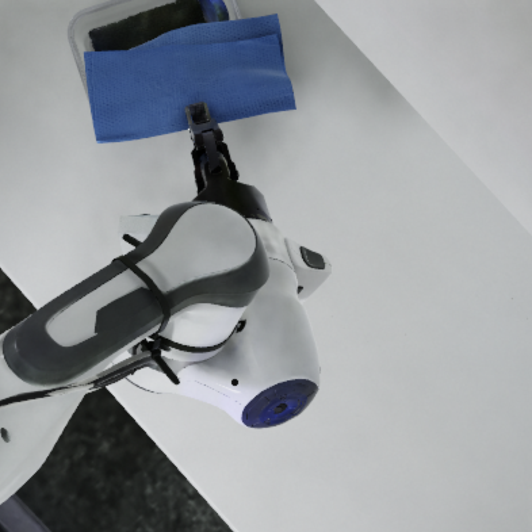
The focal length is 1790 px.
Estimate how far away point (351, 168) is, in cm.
182.6
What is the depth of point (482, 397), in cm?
180.7
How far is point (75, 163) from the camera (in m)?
1.836
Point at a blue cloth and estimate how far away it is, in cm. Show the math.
Position in the image: (156, 81)
Endpoints: (88, 97), (284, 59)
Span in pixels = √((284 - 88)² + (97 - 59)²) = 200 px
Actual span ≈ 19.8 cm
Distance from the camera = focal length · actual span / span in pixels = 1790 · 19.8 / 200 = 177.2 cm
